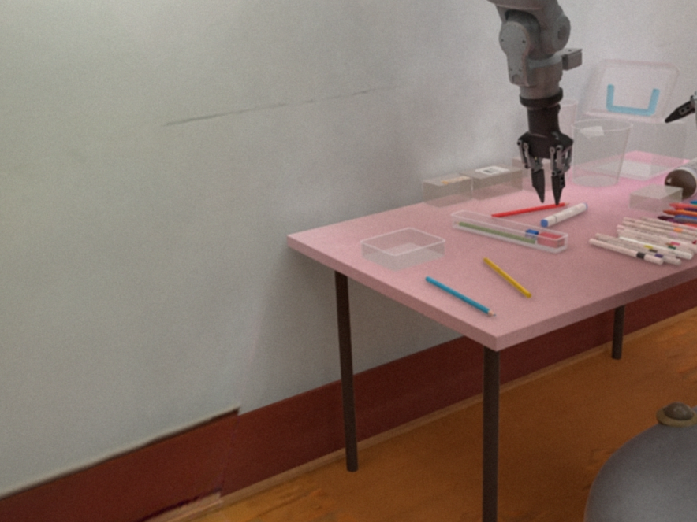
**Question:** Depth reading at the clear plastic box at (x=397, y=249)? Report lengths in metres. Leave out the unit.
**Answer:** 1.35

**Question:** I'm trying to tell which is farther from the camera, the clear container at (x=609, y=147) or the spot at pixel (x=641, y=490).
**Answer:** clear container at (x=609, y=147)

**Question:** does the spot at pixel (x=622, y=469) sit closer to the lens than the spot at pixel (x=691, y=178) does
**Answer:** Yep

